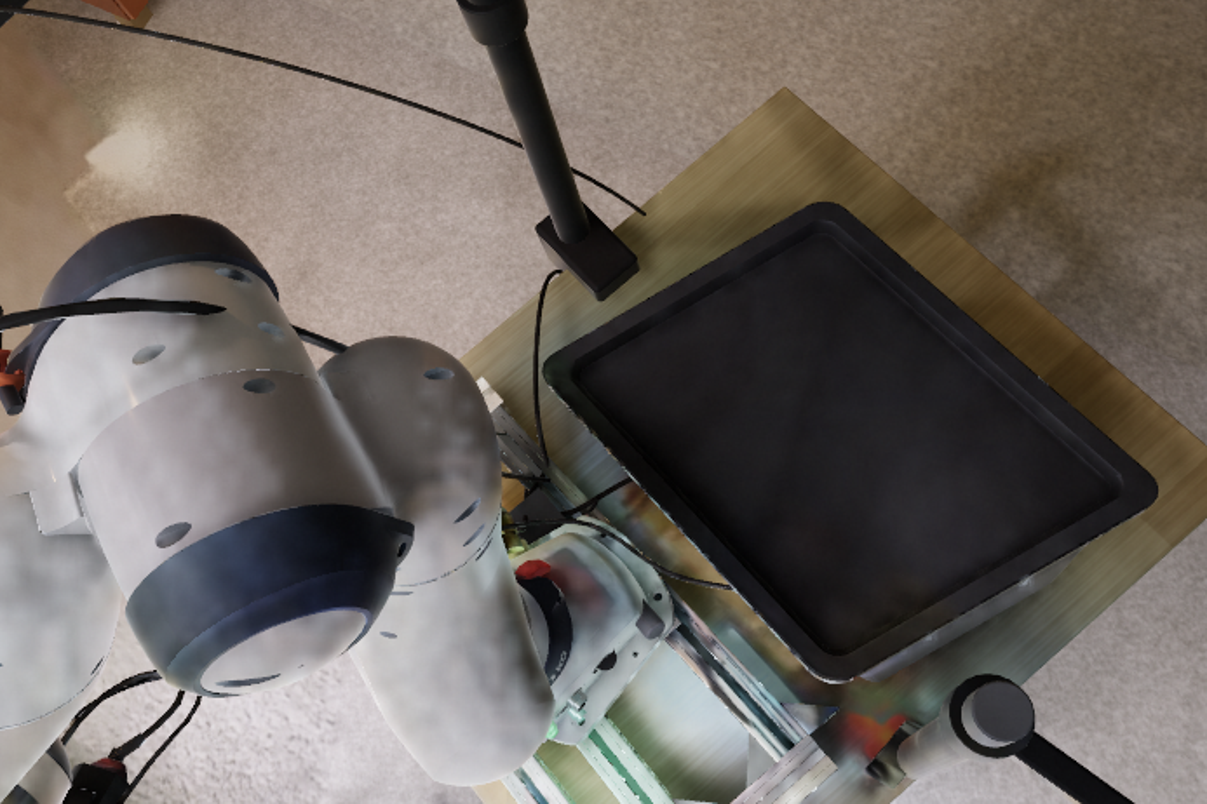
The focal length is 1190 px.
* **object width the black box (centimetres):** 38.8
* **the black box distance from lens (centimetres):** 96.9
